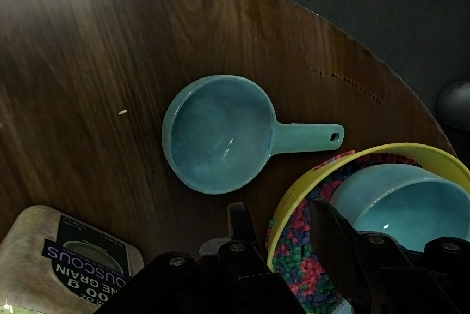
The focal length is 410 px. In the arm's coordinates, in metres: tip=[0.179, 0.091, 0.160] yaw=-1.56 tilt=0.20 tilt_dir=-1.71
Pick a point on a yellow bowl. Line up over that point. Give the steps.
Yellow bowl: at (449, 167)
Where the gripper would land: (201, 142)
Error right in the picture ≈ 0.166 m
Error up in the picture ≈ -0.023 m
Picture right, in the arm's axes = (cos(yaw), sin(yaw)) = (cos(-1.56), sin(-1.56)) = (0.011, -1.000)
Picture up, in the arm's axes = (-sin(yaw), cos(yaw)) = (1.000, 0.011)
Move = error right × picture right + error up × picture up = 0.166 × (0.011, -1.000) + (-0.023) × (1.000, 0.011) = (-0.021, -0.166) m
Goal = tip + move = (0.179, 0.091) + (-0.021, -0.166) = (0.158, -0.075) m
Distance to move = √((-0.021)² + (-0.166)²) = 0.167 m
Already lined up (within 0.02 m)? 0.167 ≥ 0.02, so no
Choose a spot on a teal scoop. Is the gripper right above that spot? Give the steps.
Teal scoop: at (227, 125)
Where the gripper would land: (201, 142)
Error right in the picture ≈ 0.021 m
Error up in the picture ≈ 0.010 m
Picture right, in the arm's axes = (cos(yaw), sin(yaw)) = (cos(-1.56), sin(-1.56)) = (0.011, -1.000)
Picture up, in the arm's axes = (-sin(yaw), cos(yaw)) = (1.000, 0.011)
Move = error right × picture right + error up × picture up = 0.021 × (0.011, -1.000) + 0.010 × (1.000, 0.011) = (0.010, -0.021) m
Goal = tip + move = (0.179, 0.091) + (0.010, -0.021) = (0.189, 0.070) m
Distance to move = √(0.010² + (-0.021)²) = 0.023 m
Lined up (within 0.02 m)? 0.023 ≥ 0.02, so no
